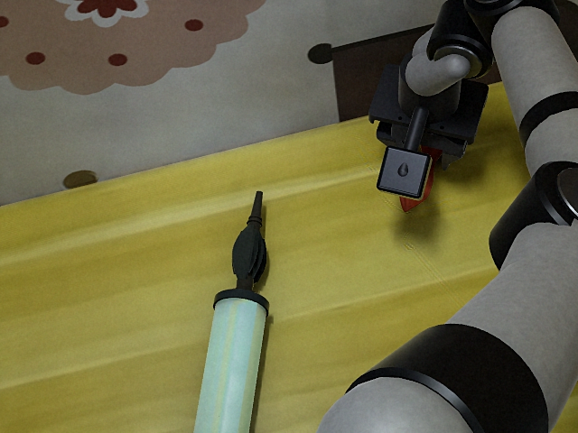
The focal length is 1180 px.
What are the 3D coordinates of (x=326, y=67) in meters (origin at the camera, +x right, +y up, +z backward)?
(0.036, 0.146, -1.144)

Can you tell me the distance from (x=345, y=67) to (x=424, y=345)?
2.023 feet

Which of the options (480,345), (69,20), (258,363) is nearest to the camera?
(480,345)

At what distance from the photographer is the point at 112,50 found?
1.039m

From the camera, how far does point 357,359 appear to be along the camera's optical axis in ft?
3.570

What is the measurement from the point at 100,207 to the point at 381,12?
1.144 feet

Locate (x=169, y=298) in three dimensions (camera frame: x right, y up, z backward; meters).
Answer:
(-0.116, -0.079, -1.136)

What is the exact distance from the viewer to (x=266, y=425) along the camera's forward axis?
1059 millimetres

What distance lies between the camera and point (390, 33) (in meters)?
1.118

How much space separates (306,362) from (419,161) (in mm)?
214

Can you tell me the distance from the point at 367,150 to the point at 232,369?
29.9cm

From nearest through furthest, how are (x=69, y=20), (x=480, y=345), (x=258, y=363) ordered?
1. (x=480, y=345)
2. (x=69, y=20)
3. (x=258, y=363)

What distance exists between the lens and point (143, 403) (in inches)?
42.46

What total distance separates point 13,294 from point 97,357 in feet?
0.371

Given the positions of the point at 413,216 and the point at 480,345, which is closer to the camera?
the point at 480,345

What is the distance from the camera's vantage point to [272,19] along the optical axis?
3.443ft

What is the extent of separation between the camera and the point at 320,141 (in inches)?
48.19

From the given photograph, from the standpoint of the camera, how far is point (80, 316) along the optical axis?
3.712 ft

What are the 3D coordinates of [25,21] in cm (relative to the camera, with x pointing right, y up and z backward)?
(-21.9, 16.3, -98.0)

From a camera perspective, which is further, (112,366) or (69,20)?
(112,366)

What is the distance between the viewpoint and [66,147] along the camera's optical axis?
1.153 meters

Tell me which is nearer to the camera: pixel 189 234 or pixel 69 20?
pixel 69 20

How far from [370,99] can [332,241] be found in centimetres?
16.4
